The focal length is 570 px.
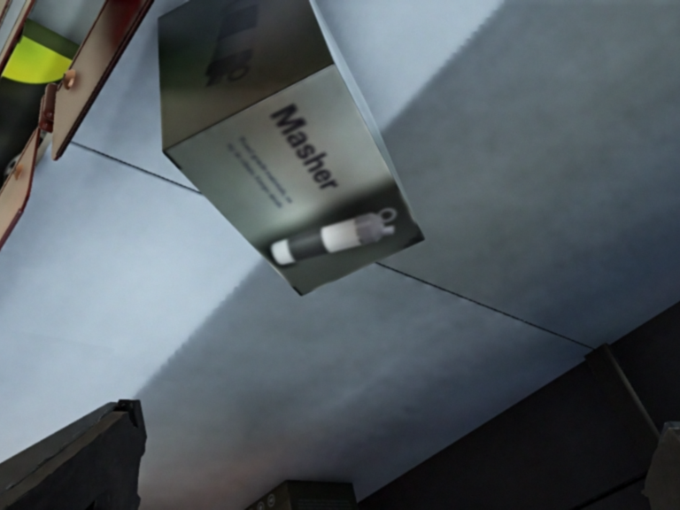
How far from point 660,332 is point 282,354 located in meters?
0.435

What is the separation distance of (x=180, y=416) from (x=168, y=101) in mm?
414

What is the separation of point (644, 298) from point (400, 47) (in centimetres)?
44.6

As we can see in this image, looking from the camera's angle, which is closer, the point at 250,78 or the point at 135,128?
the point at 250,78

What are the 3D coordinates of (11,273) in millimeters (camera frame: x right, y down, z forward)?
(-209, 12, 375)

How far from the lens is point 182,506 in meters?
0.746

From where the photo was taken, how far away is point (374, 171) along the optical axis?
23.6cm

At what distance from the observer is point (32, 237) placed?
356 millimetres

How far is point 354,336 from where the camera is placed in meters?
0.526

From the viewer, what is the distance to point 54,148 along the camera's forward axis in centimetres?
27.9

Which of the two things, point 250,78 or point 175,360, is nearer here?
point 250,78

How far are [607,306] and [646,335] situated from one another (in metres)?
0.092

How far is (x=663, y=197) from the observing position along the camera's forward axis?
46.8cm

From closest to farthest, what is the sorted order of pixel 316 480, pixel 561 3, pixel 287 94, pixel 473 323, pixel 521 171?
pixel 287 94 → pixel 561 3 → pixel 521 171 → pixel 473 323 → pixel 316 480

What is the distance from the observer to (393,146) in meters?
0.362

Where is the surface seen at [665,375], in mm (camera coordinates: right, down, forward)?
(363, 135, 613)

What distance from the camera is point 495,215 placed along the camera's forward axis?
1.433 feet
